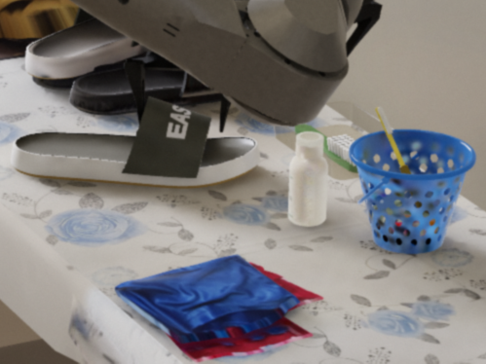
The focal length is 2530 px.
Query: 0.1 m wide hole, the white bottle seen at [309, 188] pass or not
Answer in JSON.
Result: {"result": true}
Query: how far away is the white bottle seen at [309, 188] from the blue basket seen at [433, 188]
(Unit: metres) Answer in JSON.
Result: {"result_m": 0.16}
Query: Before I go further, how long is the white bottle seen at [309, 188] in metres? Answer in JSON.
Result: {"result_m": 0.08}
